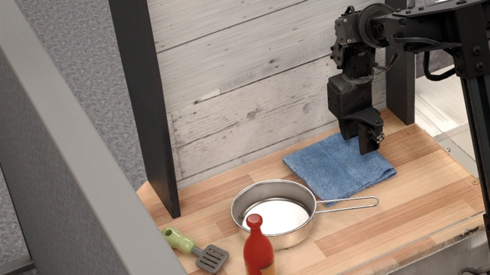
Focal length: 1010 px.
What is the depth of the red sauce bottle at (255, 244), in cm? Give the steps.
True size: about 3.0 cm
Edge pixels: (243, 246), (271, 243)
Apparent size = sqrt((271 - 243)^2 + (246 - 243)^2) = 28 px
Depth = focal length * true size / apparent size = 1010 * 3.0 / 28 = 108.2 cm
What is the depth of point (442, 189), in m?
1.22
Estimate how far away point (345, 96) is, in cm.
118.8
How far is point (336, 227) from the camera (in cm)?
118.8
